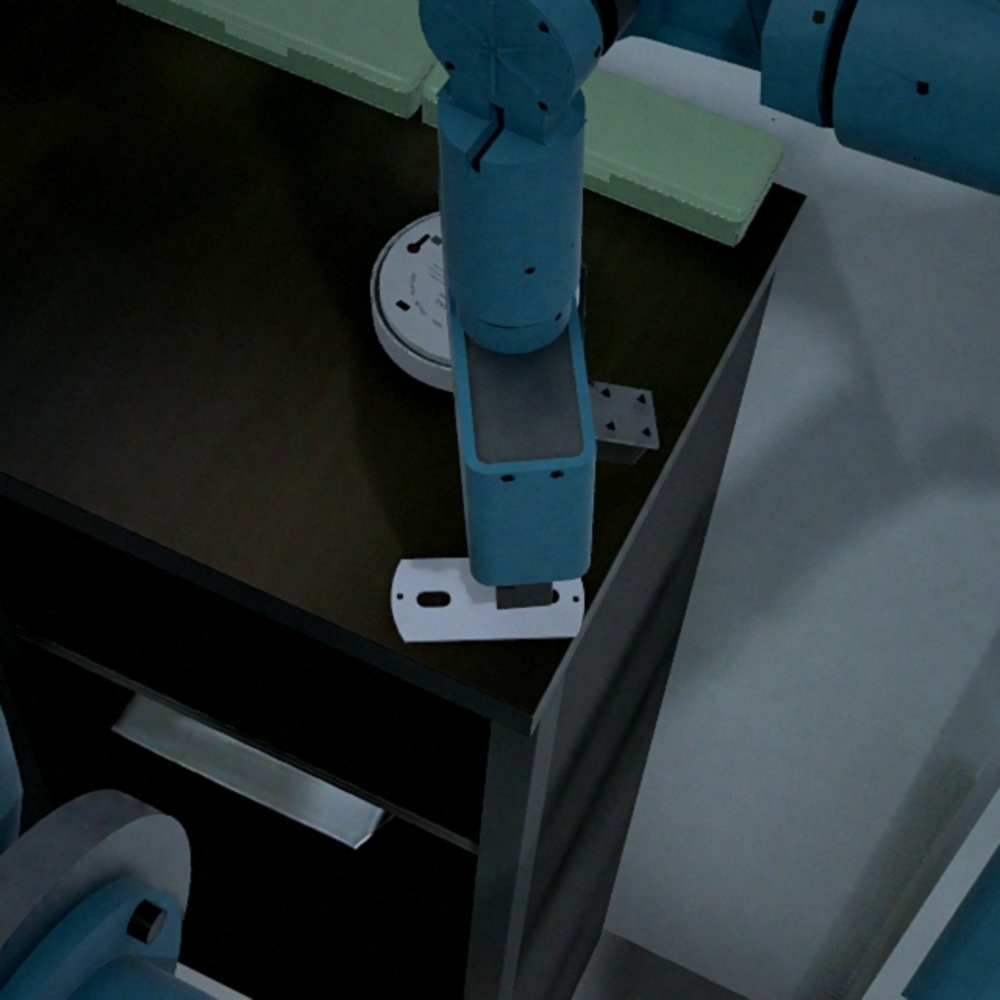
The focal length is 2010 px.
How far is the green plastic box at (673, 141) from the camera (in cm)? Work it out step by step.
Real span: about 6.2 cm
Edges: (645, 212), (689, 103)
Span in the image = sqrt((689 - 645)^2 + (212 - 103)^2) = 118 px
Depth = focal length * real span / span in the image = 2010 * 6.2 / 118 = 105.6 cm
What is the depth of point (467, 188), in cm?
65.1
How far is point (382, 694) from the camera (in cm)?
118.2
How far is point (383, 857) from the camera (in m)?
1.340
